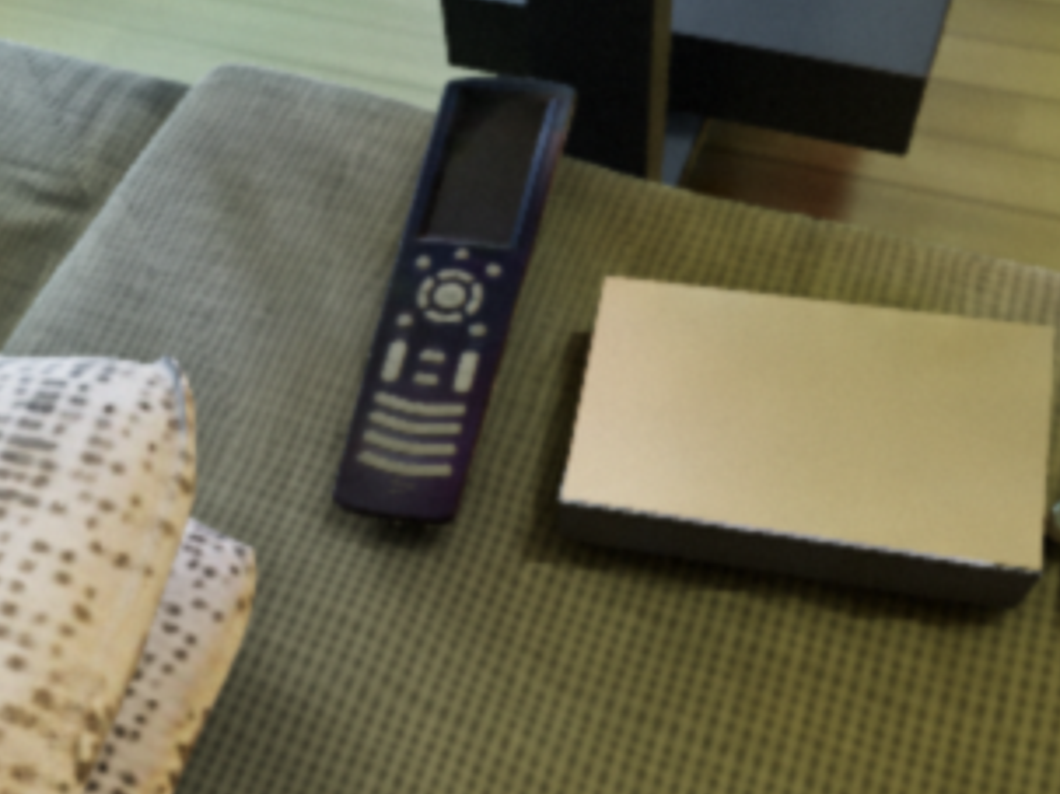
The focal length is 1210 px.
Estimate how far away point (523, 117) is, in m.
0.561
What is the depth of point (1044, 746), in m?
0.425
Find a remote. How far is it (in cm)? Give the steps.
Position in the image: (488, 218)
Endpoints: (388, 279), (513, 315)
Apparent span = √((513 - 388)² + (315 - 279)²) = 130 px
Real span ≈ 5.7 cm
Distance = focal length × real span / apparent span = 1210 × 5.7 / 130 = 53.1 cm
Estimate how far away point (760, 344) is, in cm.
47.4
